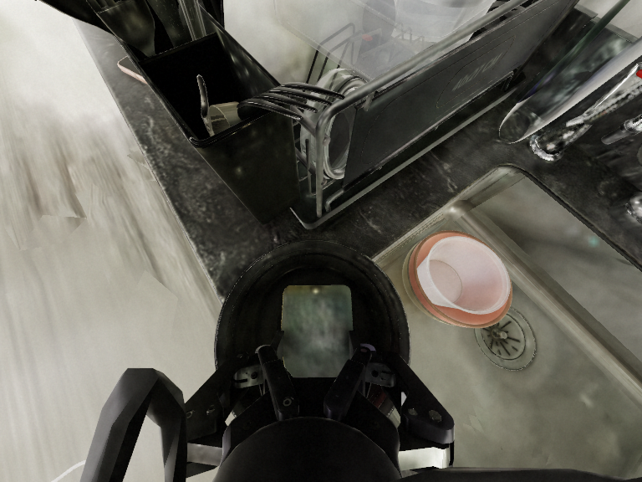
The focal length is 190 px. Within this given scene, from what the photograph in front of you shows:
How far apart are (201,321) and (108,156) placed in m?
1.362

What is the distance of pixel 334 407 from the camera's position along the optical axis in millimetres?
92

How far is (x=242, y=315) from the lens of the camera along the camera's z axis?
19.1cm

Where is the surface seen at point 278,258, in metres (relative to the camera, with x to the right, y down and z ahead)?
(-0.044, 0.018, 0.196)

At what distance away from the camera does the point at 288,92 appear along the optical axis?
7.8 cm

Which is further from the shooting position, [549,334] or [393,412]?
[549,334]

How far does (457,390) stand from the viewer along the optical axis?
1.071ft

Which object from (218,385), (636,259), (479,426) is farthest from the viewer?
(479,426)

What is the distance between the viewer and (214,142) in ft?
0.315

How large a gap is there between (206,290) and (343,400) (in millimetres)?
1167

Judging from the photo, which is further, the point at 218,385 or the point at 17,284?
the point at 17,284

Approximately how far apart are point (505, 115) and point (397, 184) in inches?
10.24

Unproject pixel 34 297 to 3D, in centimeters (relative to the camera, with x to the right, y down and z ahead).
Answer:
(-154.9, 30.5, 101.1)

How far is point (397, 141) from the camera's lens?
19.0cm

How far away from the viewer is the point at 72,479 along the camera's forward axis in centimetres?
79.4

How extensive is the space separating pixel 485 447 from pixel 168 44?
0.665 meters

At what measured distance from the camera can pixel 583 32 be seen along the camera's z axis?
0.259m
